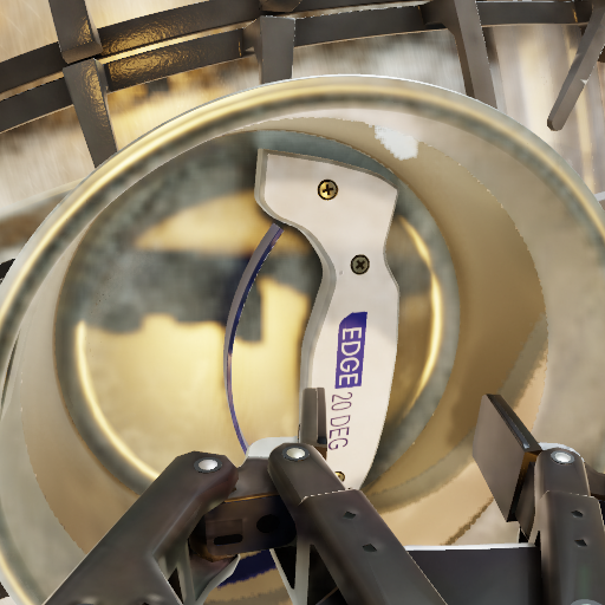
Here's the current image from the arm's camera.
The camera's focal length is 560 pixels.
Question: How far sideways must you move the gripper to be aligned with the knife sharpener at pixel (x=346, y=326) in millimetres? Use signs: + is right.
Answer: -14

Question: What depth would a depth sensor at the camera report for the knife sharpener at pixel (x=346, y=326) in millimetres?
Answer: 199

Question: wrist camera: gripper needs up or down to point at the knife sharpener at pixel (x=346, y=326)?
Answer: up

